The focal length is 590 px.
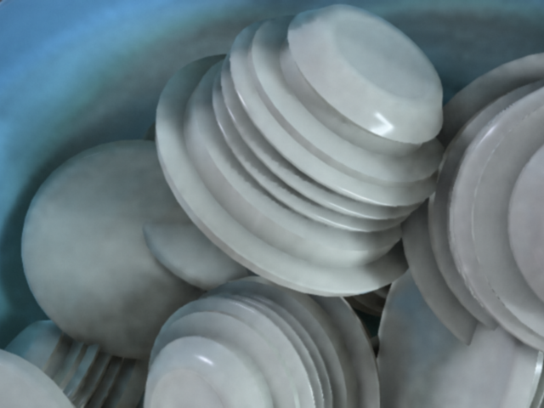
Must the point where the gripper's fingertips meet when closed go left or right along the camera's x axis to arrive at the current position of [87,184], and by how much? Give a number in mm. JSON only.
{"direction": "left", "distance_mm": 63}

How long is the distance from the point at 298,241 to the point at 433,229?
0.119ft

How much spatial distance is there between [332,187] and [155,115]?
132mm

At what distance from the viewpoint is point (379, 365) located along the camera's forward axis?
0.21m

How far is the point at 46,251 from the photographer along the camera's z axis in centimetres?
20.9

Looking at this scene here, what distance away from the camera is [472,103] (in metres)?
0.15

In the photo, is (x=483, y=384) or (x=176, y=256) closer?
(x=483, y=384)

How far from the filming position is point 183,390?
0.17 metres

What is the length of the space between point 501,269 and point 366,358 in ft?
0.23

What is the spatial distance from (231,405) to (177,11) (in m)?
0.11

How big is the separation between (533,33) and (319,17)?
74 millimetres

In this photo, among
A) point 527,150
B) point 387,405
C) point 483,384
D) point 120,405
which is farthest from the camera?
point 120,405

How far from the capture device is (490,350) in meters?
0.15

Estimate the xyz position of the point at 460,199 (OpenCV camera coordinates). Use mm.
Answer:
(43, -1, 132)

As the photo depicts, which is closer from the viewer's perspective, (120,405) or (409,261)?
(409,261)

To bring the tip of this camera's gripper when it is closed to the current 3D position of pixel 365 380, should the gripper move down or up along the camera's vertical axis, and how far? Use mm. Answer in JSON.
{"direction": "down", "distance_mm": 38}

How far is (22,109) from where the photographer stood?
0.16m

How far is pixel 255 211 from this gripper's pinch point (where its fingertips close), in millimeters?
50

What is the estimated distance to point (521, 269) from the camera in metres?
0.12

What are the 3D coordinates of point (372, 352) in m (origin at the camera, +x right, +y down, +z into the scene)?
(0.032, 0.047, 0.186)

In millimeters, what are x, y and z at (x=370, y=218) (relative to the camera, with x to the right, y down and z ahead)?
(24, 4, 141)

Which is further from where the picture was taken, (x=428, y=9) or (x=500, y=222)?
(x=428, y=9)

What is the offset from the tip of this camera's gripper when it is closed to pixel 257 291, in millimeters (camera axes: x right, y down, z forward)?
(-4, 11, 104)

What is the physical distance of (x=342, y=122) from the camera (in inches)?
5.21

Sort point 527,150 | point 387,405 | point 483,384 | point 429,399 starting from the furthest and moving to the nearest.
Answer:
1. point 387,405
2. point 429,399
3. point 483,384
4. point 527,150

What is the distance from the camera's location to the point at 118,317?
0.717ft

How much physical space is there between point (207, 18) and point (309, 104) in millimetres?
46
